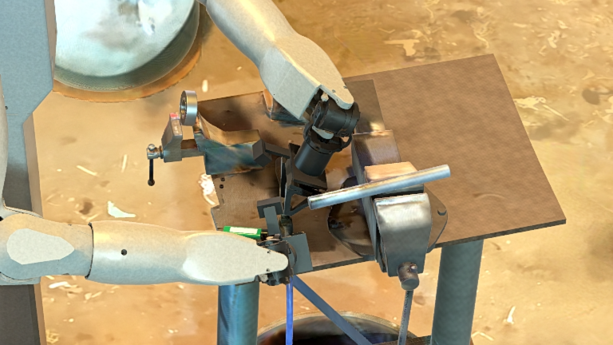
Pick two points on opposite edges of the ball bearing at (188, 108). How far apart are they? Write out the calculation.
True span ≈ 6.5 cm
Edges: (188, 90), (188, 125)
Span in the image = 125 - 90 = 35 px
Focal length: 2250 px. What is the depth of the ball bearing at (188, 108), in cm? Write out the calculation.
Distance from the camera = focal length * true span / span in the image = 2250 * 6.5 / 35 = 417.9 cm
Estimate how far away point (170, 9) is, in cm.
578.9
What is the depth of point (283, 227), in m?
4.071
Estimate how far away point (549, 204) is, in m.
4.147
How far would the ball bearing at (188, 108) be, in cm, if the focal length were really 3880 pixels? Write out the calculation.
Distance from the camera = focal length * true span / span in the image = 3880 * 6.5 / 35 = 720.6 cm
